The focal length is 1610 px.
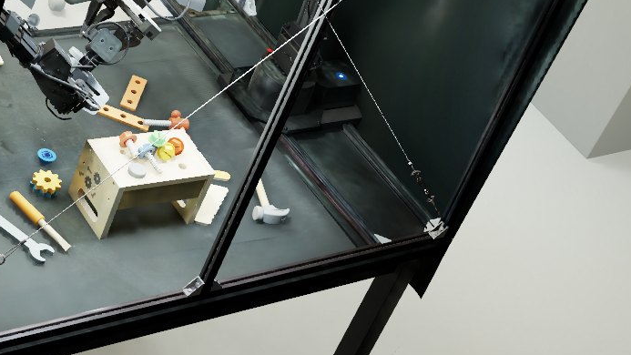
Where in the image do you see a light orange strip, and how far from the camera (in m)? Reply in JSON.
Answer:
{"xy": [127, 94], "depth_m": 3.183}

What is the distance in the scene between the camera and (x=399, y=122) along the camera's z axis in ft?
10.668

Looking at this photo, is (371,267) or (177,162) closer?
(177,162)

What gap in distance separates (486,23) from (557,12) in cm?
19.4

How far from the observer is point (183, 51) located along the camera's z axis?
3378mm

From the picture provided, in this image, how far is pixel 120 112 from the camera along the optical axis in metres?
3.130

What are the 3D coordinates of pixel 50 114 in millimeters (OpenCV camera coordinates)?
(-504, -120, 3056)

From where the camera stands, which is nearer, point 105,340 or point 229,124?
point 105,340

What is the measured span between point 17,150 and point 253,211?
454 millimetres

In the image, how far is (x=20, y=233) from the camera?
108.75 inches

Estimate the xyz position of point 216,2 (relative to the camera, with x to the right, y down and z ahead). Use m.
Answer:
(-0.229, -0.404, 3.698)

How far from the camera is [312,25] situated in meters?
2.471

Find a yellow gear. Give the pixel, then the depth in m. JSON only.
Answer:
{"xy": [46, 187], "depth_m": 2.865}

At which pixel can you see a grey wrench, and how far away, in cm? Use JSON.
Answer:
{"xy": [19, 235], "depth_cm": 275.8}

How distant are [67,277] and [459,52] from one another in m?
0.885

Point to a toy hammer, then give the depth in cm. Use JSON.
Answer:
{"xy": [267, 217], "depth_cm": 302.9}

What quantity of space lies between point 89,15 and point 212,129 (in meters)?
0.440

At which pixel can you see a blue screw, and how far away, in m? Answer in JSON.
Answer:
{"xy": [150, 148], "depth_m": 2.825}

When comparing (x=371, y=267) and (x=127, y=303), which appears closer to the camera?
(x=127, y=303)

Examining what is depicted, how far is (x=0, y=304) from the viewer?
8.633 ft

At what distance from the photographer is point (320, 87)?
10.914ft

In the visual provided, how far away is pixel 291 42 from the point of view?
10.631 ft
